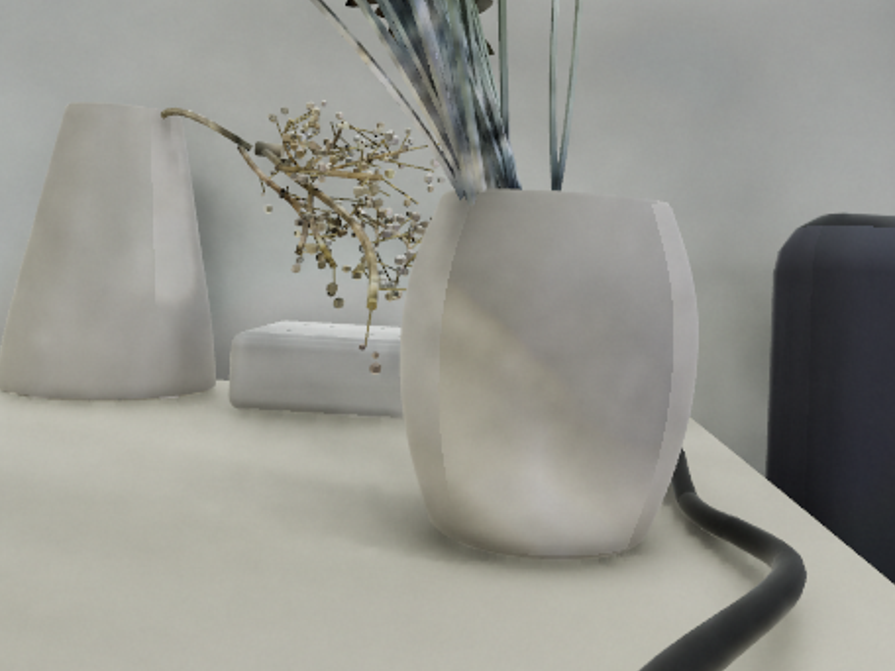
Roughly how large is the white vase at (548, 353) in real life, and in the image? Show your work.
Physical size ≈ 8.0 cm
Endpoints: (541, 559), (555, 190)
Size in the image = sqrt((555 - 541)^2 + (559 - 190)^2) = 369 px
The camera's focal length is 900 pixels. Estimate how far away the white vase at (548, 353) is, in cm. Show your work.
Depth = focal length * physical size / size in the image = 900 * 8.0 / 369 = 19.5 cm
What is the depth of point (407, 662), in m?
0.145
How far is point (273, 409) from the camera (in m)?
0.359
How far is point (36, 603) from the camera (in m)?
0.160
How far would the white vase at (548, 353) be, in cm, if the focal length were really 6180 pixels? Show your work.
Depth = focal length * physical size / size in the image = 6180 * 8.0 / 369 = 134.0 cm
